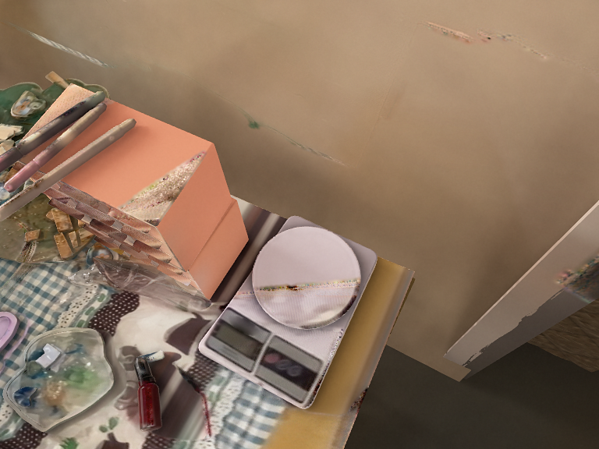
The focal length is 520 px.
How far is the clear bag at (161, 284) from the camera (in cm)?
70.2
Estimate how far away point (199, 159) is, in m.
0.503
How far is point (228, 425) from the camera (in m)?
0.619
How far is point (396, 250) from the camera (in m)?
1.013
